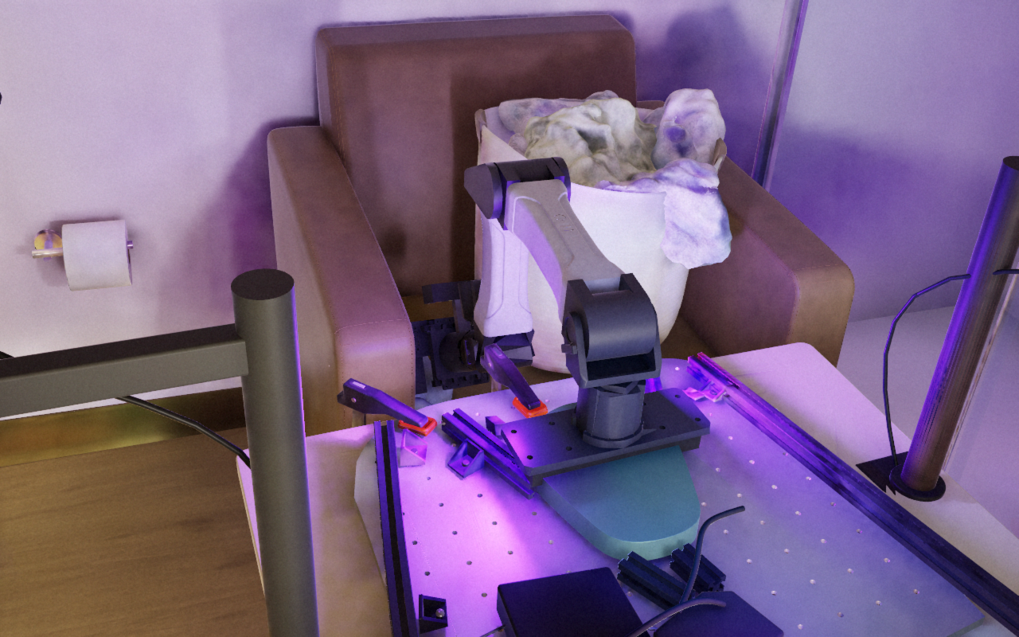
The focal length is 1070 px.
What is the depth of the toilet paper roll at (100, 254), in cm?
180.0
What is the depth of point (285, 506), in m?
0.651
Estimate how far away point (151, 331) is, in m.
2.089
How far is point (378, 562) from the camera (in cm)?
94.4
